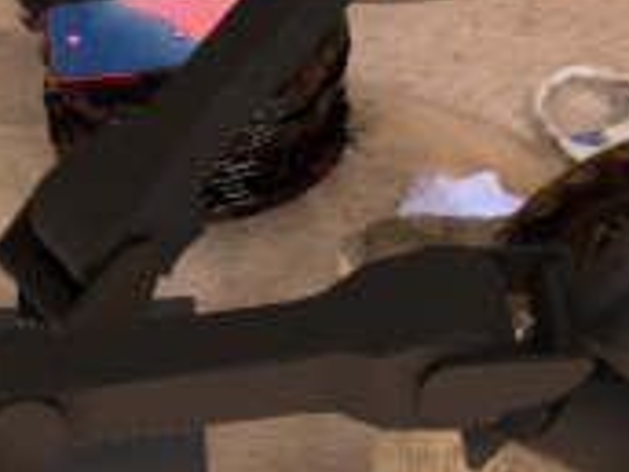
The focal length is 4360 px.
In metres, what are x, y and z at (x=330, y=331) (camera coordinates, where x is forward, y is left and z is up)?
(1.866, -0.007, -0.041)

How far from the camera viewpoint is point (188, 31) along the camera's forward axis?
277.9 cm

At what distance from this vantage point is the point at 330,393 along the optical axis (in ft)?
6.148

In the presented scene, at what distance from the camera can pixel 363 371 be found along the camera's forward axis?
185.7 centimetres

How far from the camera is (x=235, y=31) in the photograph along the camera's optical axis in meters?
2.417

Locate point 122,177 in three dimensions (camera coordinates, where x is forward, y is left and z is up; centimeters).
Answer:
(241.6, 10.7, 3.2)

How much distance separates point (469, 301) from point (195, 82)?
1.920 ft

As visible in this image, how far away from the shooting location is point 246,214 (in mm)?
2770

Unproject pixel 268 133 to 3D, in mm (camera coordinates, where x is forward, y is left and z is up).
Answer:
(2761, 29, 65)

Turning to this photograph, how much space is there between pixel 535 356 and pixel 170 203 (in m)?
0.597

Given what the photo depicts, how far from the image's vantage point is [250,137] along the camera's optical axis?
272.4cm

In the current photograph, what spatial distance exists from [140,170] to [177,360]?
557mm

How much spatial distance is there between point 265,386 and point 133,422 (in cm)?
5.9

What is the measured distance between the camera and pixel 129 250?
2405mm

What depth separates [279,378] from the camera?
1.866 metres

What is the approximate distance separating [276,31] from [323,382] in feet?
1.844

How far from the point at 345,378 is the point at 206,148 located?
0.576 meters

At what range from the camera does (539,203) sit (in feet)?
7.792
